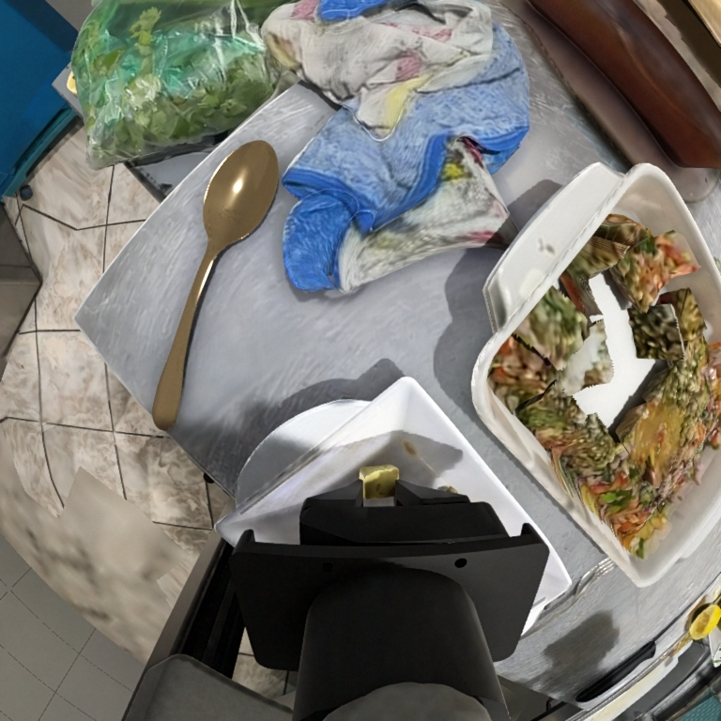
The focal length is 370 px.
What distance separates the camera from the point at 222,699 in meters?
0.238

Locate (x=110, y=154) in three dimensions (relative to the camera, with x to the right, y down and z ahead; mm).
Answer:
(-217, -178, 234)

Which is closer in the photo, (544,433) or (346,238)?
(346,238)

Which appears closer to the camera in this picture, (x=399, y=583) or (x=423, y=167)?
(x=399, y=583)

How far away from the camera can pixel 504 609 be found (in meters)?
0.102

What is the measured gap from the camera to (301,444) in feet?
0.560

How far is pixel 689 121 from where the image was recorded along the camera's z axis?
146 millimetres

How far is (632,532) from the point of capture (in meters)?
0.226

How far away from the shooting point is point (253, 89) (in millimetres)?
210

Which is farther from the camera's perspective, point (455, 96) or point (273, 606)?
point (455, 96)

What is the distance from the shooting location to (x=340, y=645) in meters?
0.072

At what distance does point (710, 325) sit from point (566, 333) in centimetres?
14.5

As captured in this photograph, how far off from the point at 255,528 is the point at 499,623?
14.1 centimetres

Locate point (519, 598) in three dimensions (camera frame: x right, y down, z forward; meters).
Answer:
(0.055, 0.082, 0.101)

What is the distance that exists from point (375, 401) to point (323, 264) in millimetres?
76

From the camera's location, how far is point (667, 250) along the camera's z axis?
0.584 feet

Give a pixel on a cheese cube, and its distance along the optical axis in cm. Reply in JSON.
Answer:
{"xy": [383, 485], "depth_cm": 19.2}

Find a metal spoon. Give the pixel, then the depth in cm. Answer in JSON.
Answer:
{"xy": [255, 176], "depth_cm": 18.7}

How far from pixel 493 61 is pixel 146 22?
0.260 m
